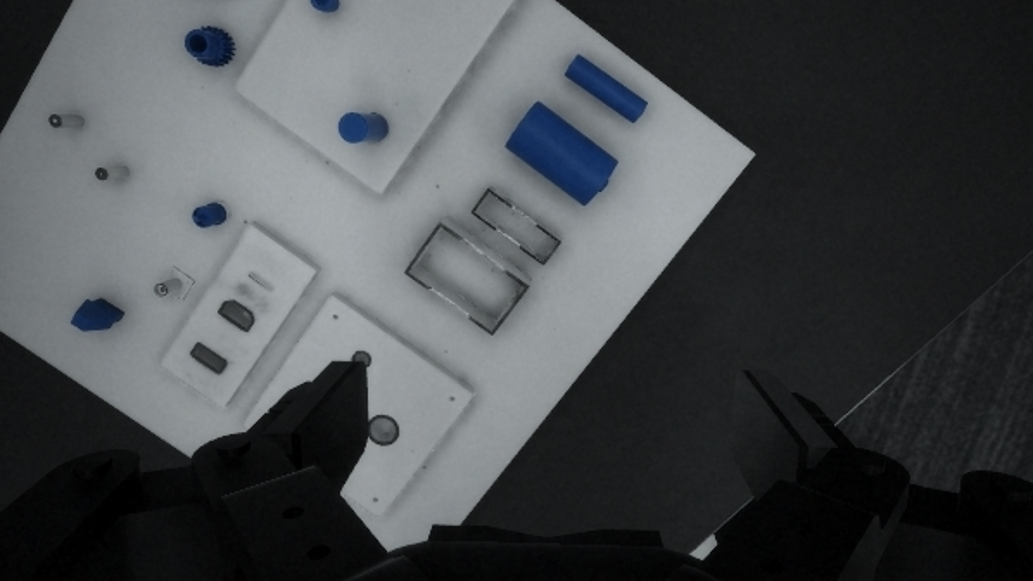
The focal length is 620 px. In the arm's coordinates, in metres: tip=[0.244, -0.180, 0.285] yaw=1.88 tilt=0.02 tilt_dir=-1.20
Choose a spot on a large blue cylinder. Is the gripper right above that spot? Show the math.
Large blue cylinder: at (577, 168)
Going straight down, the gripper lands at: (564, 230)
Error right in the picture ≈ 0.007 m
Error up in the picture ≈ 0.041 m
Picture right, in the arm's axes = (cos(yaw), sin(yaw)) = (cos(1.88), sin(1.88)) = (-0.304, 0.953)
Picture up, in the arm's axes = (-sin(yaw), cos(yaw)) = (-0.953, -0.304)
Move = error right × picture right + error up × picture up = 0.007 × (-0.304, 0.953) + 0.041 × (-0.953, -0.304) = (-0.041, -0.006) m
New position = tip + move = (0.244, -0.180) + (-0.041, -0.006) = (0.203, -0.186) m
Length of the move = √((-0.041)² + (-0.006)²) = 0.041 m
Lined up (within 0.02 m)? 0.041 ≥ 0.02, so no
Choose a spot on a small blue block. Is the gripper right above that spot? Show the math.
Small blue block: at (109, 315)
Going straight down, the gripper lands at: (564, 230)
Error right in the picture ≈ -0.287 m
Error up in the picture ≈ -0.060 m
Picture right, in the arm's axes = (cos(yaw), sin(yaw)) = (cos(1.88), sin(1.88)) = (-0.304, 0.953)
Picture up, in the arm's axes = (-sin(yaw), cos(yaw)) = (-0.953, -0.304)
Move = error right × picture right + error up × picture up = -0.287 × (-0.304, 0.953) + (-0.060) × (-0.953, -0.304) = (0.144, -0.255) m
New position = tip + move = (0.244, -0.180) + (0.144, -0.255) = (0.388, -0.435) m
Length of the move = √(0.144² + (-0.255)²) = 0.293 m
Lined up (within 0.02 m)? 0.293 ≥ 0.02, so no
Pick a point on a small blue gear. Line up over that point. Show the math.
Small blue gear: at (199, 45)
Going straight down, the gripper lands at: (564, 230)
Error right in the picture ≈ -0.217 m
Error up in the picture ≈ 0.106 m
Picture right, in the arm's axes = (cos(yaw), sin(yaw)) = (cos(1.88), sin(1.88)) = (-0.304, 0.953)
Picture up, in the arm's axes = (-sin(yaw), cos(yaw)) = (-0.953, -0.304)
Move = error right × picture right + error up × picture up = -0.217 × (-0.304, 0.953) + 0.106 × (-0.953, -0.304) = (-0.035, -0.239) m
New position = tip + move = (0.244, -0.180) + (-0.035, -0.239) = (0.209, -0.419) m
Length of the move = √((-0.035)² + (-0.239)²) = 0.242 m
Lined up to begin with (within 0.02 m)? 0.242 ≥ 0.02, so no
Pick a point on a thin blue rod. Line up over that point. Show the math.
Thin blue rod: at (608, 87)
Going straight down, the gripper lands at: (564, 230)
Error right in the picture ≈ 0.023 m
Error up in the picture ≈ 0.086 m
Picture right, in the arm's axes = (cos(yaw), sin(yaw)) = (cos(1.88), sin(1.88)) = (-0.304, 0.953)
Picture up, in the arm's axes = (-sin(yaw), cos(yaw)) = (-0.953, -0.304)
Move = error right × picture right + error up × picture up = 0.023 × (-0.304, 0.953) + 0.086 × (-0.953, -0.304) = (-0.089, -0.004) m
New position = tip + move = (0.244, -0.180) + (-0.089, -0.004) = (0.155, -0.184) m
Length of the move = √((-0.089)² + (-0.004)²) = 0.089 m
Lined up to begin with (within 0.02 m)? 0.089 ≥ 0.02, so no
